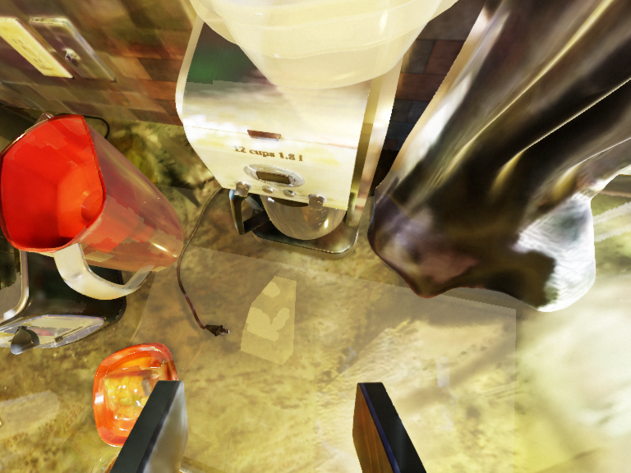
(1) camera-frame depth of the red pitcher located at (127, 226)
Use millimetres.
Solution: 372mm.
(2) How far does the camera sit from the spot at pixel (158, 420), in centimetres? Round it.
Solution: The depth is 6cm.
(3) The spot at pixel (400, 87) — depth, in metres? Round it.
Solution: About 0.45m.
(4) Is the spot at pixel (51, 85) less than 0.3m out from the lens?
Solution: No
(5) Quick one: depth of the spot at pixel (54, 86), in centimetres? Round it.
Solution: Somewhere near 58cm.
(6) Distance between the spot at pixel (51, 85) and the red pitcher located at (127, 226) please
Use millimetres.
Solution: They're about 510mm apart.
